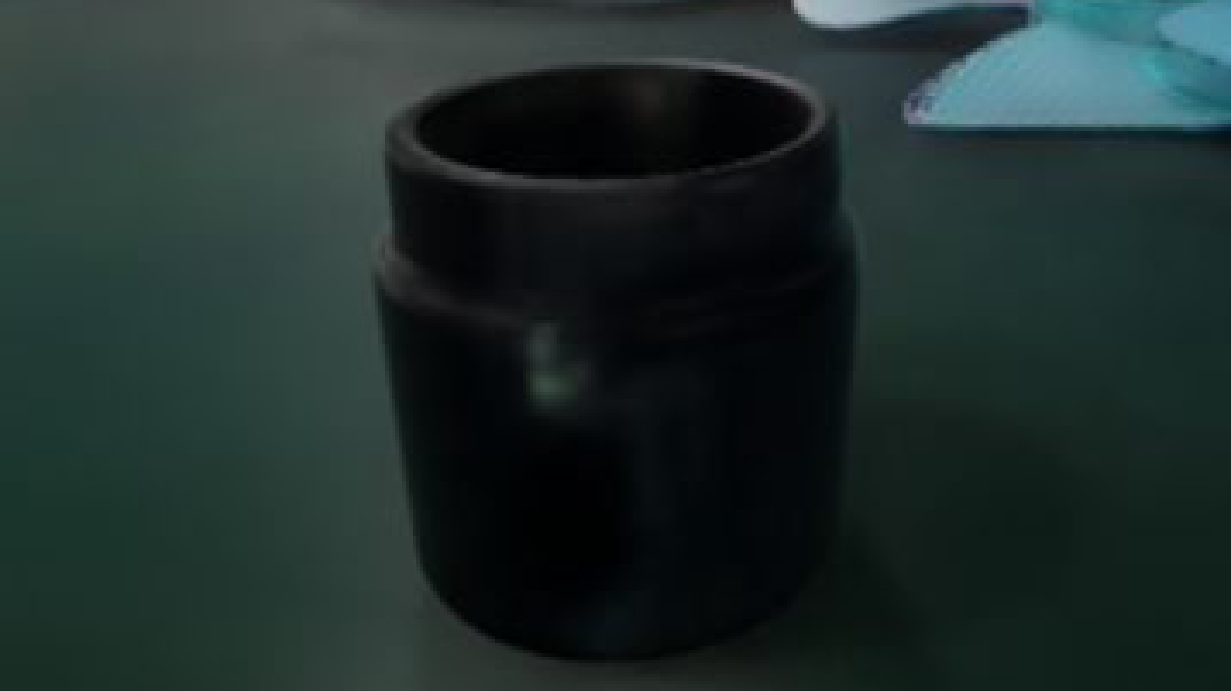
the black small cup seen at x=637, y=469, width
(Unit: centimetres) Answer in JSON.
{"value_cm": 3.3}

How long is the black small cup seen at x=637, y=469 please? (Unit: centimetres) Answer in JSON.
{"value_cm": 5.0}

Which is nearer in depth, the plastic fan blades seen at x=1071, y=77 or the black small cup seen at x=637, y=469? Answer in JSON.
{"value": "black small cup"}

